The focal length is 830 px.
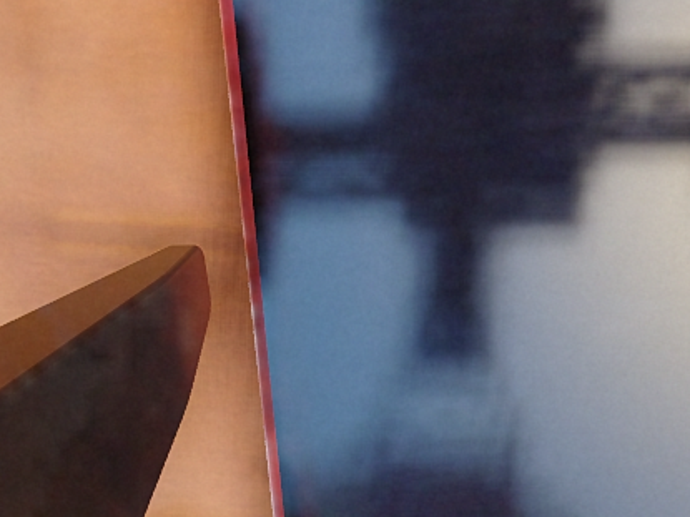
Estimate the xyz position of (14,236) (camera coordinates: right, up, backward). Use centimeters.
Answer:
(-5.0, 0.4, -13.2)

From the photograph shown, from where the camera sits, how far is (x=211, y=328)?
0.442 ft

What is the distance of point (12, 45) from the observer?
119 mm

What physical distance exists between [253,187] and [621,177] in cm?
4.8

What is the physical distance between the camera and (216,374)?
0.138 meters

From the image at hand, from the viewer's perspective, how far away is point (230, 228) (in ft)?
0.417

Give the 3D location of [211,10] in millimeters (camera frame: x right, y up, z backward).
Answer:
(-18, 34, -114)

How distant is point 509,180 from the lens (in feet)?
0.347

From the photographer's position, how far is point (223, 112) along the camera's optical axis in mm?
120

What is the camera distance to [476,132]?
0.340 ft

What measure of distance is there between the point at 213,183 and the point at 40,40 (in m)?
0.031

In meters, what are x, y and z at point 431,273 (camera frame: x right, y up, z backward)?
(0.012, -0.002, -0.112)

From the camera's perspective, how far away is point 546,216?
10.7 cm

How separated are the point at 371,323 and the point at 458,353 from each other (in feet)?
0.042

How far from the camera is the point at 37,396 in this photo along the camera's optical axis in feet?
0.254

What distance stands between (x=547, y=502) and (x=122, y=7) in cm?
9.4
